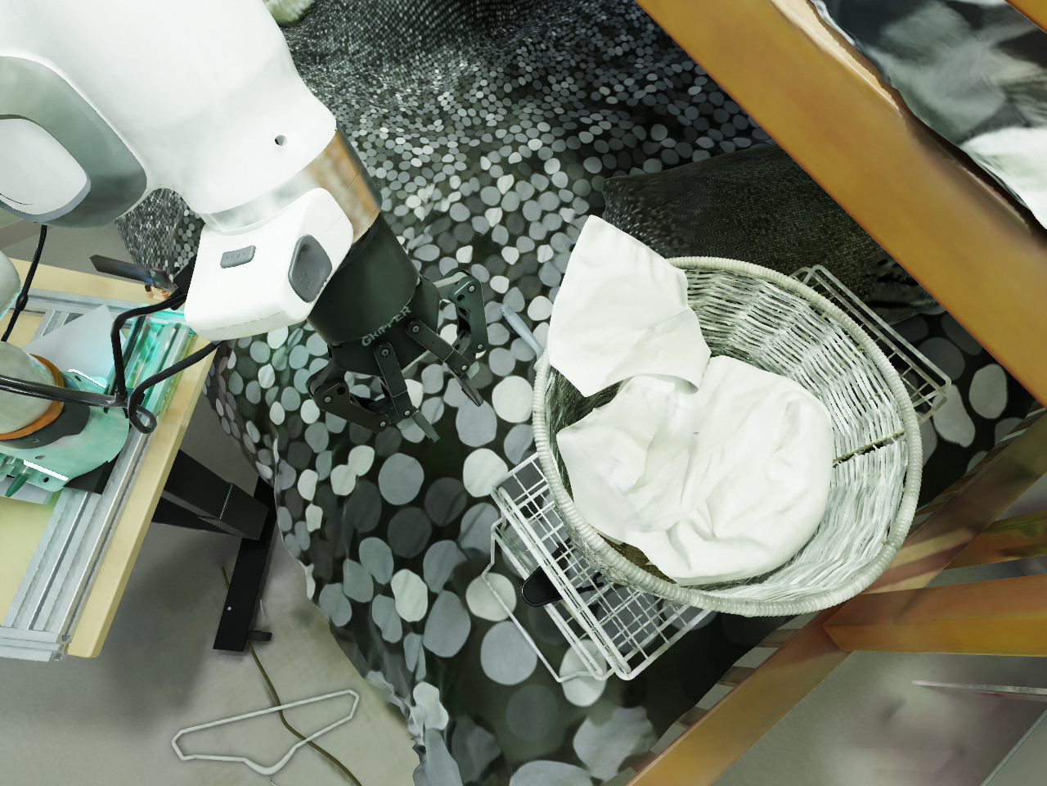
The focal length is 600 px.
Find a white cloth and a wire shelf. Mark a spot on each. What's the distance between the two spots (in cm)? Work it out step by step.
White cloth: pixel (699, 485), depth ≈ 49.7 cm
Wire shelf: pixel (501, 503), depth ≈ 68.0 cm
Difference in the image plane ≈ 17.9 cm
Depth difference = 68.0 - 49.7 = 18.3 cm
Straight-line distance = √(difference in the image plane² + depth difference²) = √(17.9² + 18.3²) = 25.6 cm
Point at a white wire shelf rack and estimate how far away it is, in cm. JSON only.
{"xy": [549, 606], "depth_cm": 79.2}
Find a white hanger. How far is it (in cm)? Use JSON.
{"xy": [286, 757], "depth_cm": 149.8}
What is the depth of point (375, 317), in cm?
35.3
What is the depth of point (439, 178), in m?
1.26
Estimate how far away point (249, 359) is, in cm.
112.6
